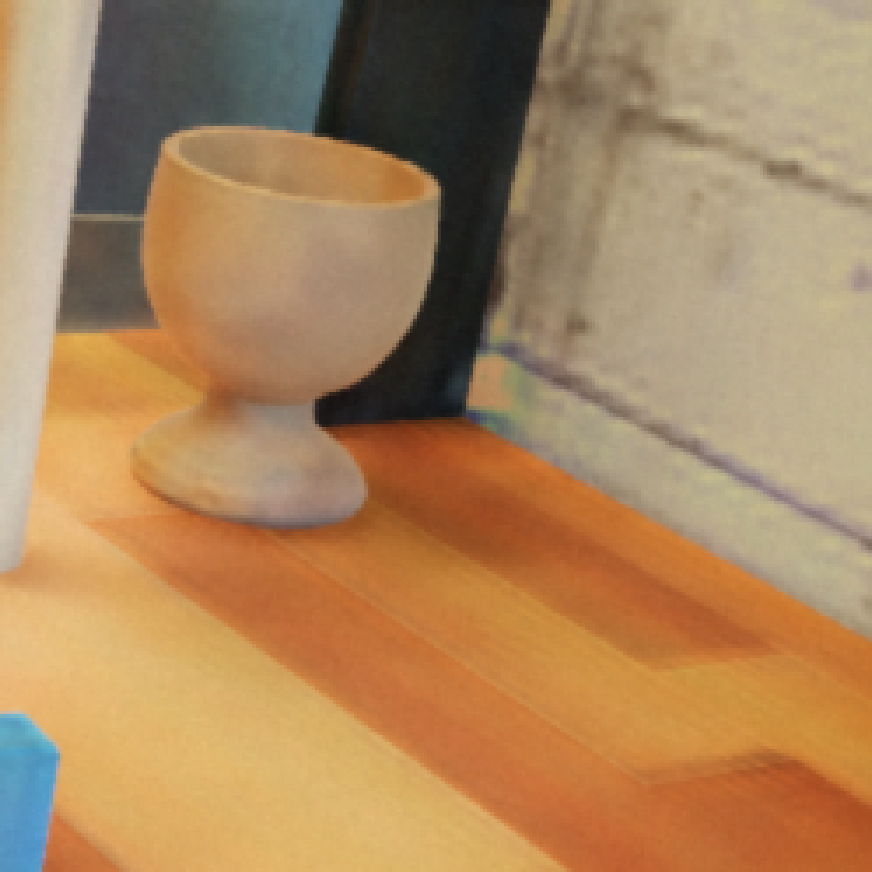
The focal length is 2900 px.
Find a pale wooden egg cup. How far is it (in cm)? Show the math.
Location: (299, 239)
Edge pixels: (154, 309), (391, 349)
Size in the image = √((391 − 154)² + (349 − 309)²) = 240 px
Actual size ≈ 4.0 cm
Depth = focal length × actual size ÷ size in the image = 2900 × 4.0 ÷ 240 = 48.3 cm
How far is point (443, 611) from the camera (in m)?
0.465
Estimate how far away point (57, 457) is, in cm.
50.5
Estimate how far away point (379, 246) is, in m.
0.466
